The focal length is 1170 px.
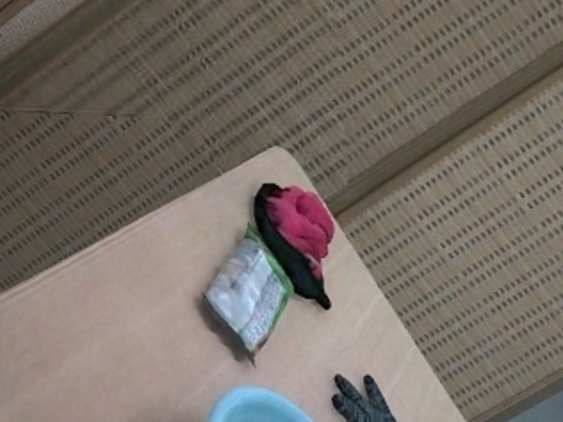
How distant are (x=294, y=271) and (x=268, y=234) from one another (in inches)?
2.28

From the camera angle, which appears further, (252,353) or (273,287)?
(273,287)

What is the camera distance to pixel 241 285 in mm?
1314

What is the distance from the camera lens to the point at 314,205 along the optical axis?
1598 mm

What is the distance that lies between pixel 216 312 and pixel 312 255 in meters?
0.279

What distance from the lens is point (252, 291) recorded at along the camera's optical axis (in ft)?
4.353

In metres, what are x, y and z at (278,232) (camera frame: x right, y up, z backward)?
(-0.003, -0.027, -1.491)

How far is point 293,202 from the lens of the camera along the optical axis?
1542mm

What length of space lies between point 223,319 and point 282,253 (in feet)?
0.742

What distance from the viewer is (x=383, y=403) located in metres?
1.506

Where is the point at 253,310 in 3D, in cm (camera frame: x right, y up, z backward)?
(-3.0, -11.1, -130.6)

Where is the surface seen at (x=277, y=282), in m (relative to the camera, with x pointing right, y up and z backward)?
(-0.005, -0.085, -1.394)

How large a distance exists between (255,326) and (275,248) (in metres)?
0.202

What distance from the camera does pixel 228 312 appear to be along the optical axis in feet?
4.190

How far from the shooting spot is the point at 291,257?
1482 mm

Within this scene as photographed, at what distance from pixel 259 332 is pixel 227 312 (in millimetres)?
46

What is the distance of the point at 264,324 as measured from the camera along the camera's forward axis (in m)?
1.308

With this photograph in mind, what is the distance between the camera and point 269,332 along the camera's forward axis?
1319mm

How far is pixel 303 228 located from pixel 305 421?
1.351 ft
